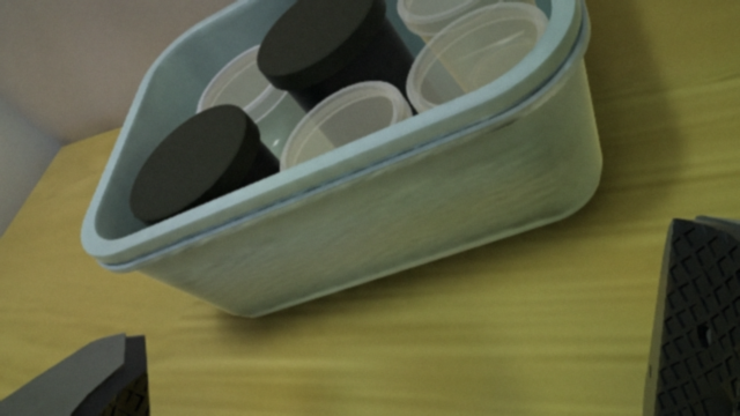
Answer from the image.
the spot at pixel (204, 112) distance to camera	12.5 inches
closer one (the spot at pixel (268, 52), the spot at pixel (108, 390))	the spot at pixel (108, 390)
closer: the spot at pixel (291, 186) or the spot at pixel (219, 252)	the spot at pixel (291, 186)
the spot at pixel (372, 176) vs the spot at pixel (5, 403) closest	the spot at pixel (5, 403)
d(the spot at pixel (108, 390), the spot at pixel (5, 403))	0.4 inches
